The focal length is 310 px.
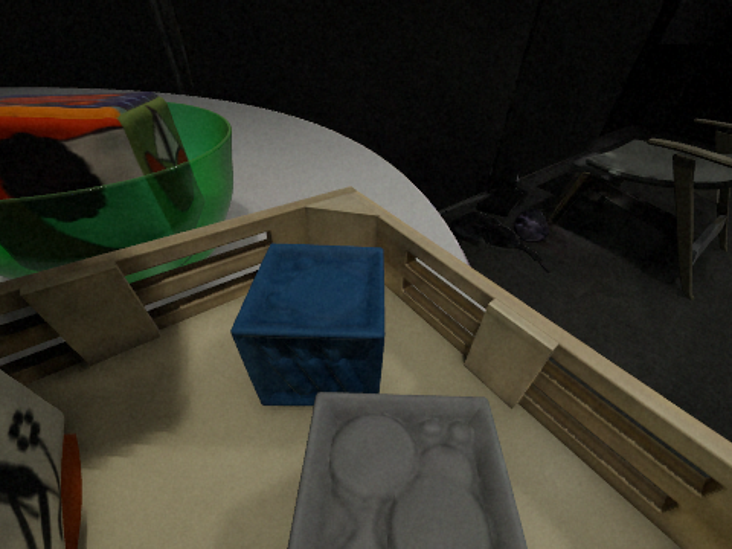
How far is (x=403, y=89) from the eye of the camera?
1.154 metres

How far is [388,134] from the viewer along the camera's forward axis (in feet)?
4.029

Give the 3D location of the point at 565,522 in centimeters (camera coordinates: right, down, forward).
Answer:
(7.7, 9.5, 11.2)

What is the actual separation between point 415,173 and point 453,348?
1390 mm

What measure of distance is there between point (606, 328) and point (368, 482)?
1.422 meters

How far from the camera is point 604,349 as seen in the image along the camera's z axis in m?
1.057

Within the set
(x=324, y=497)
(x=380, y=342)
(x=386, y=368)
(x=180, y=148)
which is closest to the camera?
(x=324, y=497)

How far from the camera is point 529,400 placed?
14.1 cm

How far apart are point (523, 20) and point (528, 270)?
3.682ft

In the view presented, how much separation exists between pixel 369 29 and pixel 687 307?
5.428 feet

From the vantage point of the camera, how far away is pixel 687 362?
101.6cm

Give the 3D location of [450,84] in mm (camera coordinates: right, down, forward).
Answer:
(368, -796, 1282)

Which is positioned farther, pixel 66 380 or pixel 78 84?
pixel 78 84

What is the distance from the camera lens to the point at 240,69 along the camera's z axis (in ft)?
2.716

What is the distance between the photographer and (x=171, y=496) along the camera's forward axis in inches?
4.85

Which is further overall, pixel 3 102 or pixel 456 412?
pixel 3 102

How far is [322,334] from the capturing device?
11.2cm
